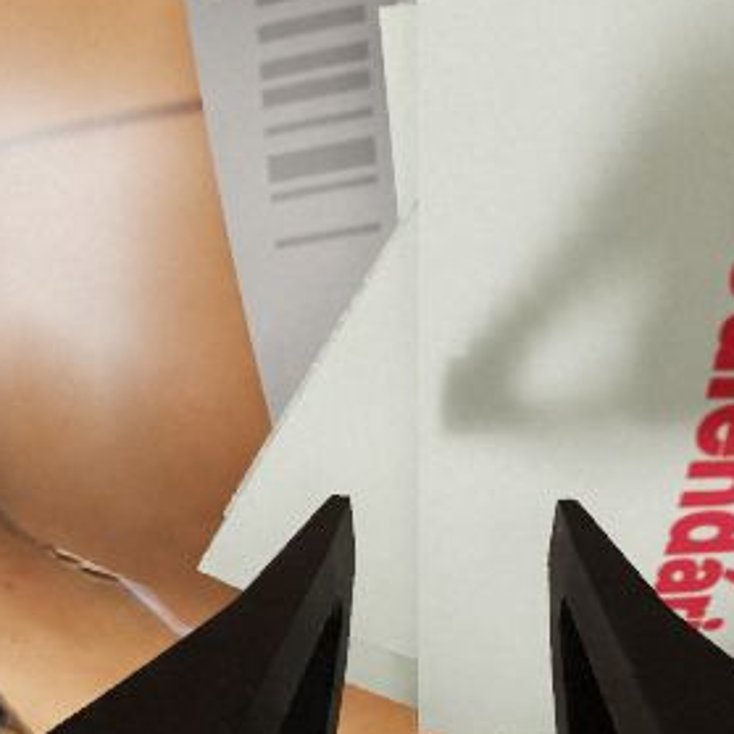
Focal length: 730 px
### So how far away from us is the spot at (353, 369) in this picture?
126 millimetres

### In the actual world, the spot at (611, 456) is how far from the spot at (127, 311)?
120 millimetres

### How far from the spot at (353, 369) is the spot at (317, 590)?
50 millimetres

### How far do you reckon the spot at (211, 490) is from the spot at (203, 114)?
107 millimetres

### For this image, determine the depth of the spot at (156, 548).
221 millimetres

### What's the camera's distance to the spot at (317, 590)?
83 millimetres

